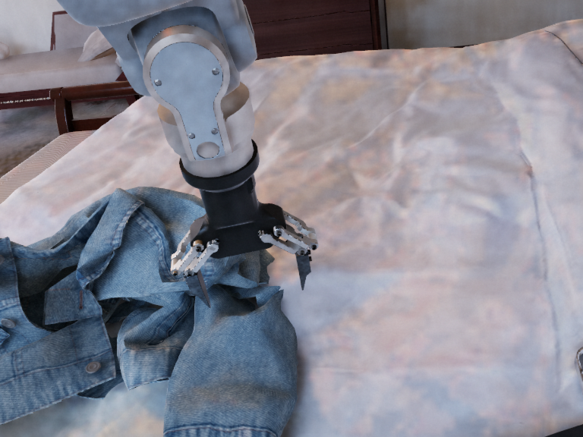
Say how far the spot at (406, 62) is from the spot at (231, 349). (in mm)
approx 1298 millimetres
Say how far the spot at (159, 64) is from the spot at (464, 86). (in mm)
approx 1208 millimetres
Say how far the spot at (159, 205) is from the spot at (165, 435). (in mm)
approx 292 millimetres
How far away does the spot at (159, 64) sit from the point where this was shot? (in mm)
Estimated at 364 millimetres.
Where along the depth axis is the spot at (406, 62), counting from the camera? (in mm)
Looks like 1677 millimetres.
